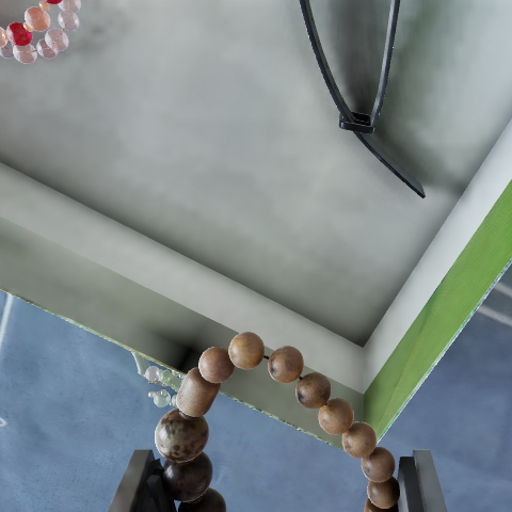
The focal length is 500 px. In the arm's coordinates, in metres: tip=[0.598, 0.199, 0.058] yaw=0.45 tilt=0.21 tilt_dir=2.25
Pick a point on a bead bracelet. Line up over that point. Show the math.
Bead bracelet: pixel (47, 46)
Spot straight below the gripper: (316, 286)
Offset right in the picture ≈ -0.098 m
Offset up in the picture ≈ 0.099 m
Picture right, in the arm's axes = (cos(yaw), sin(yaw)) = (cos(0.45), sin(0.45)) = (0.900, 0.435)
Picture up, in the arm's axes = (-sin(yaw), cos(yaw)) = (-0.435, 0.900)
Move = offset right * picture right + offset up * picture up = -0.098 * (0.900, 0.435) + 0.099 * (-0.435, 0.900) = (-0.131, 0.046) m
Goal = tip + move = (0.598, 0.199) + (-0.131, 0.046) = (0.467, 0.245) m
Distance to move = sqrt((-0.131)^2 + 0.046^2) = 0.139 m
Lined up before the move (within 0.02 m)? 0.139 >= 0.02, so no
